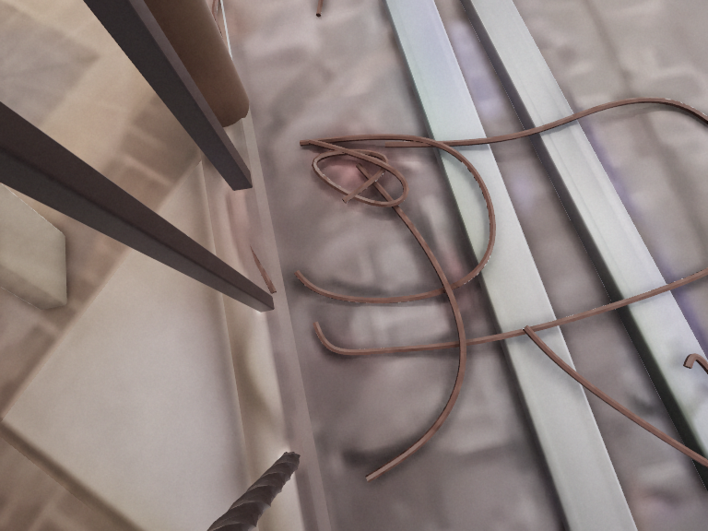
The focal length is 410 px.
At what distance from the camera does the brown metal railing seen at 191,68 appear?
26.0 cm
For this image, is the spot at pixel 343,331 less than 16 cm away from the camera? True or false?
false
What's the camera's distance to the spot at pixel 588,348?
28.9 cm
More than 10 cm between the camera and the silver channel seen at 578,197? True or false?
true
